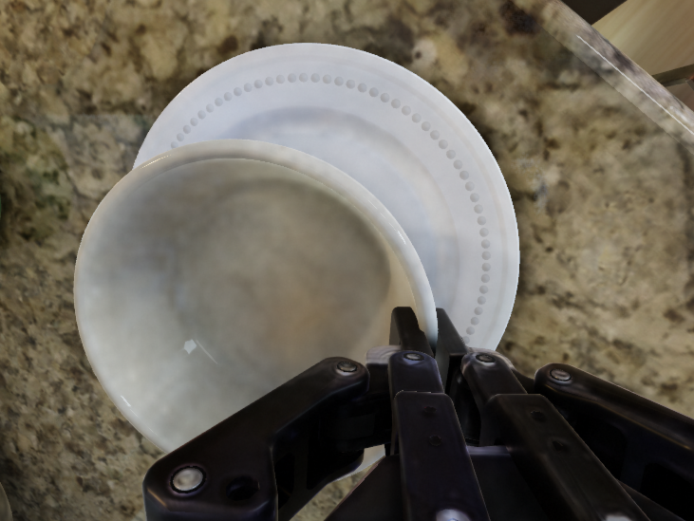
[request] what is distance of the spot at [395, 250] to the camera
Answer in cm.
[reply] Around 14.0cm.
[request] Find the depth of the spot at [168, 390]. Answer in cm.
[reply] Depth: 19.4cm.
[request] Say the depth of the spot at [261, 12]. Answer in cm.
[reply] Looks like 20.2cm.
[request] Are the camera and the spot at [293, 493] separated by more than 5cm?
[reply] yes
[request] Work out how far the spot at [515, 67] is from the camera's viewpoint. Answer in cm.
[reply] 18.7cm from the camera.
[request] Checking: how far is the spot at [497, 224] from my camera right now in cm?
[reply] The depth is 19.4cm.
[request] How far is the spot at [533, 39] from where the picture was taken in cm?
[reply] 18.3cm, roughly.
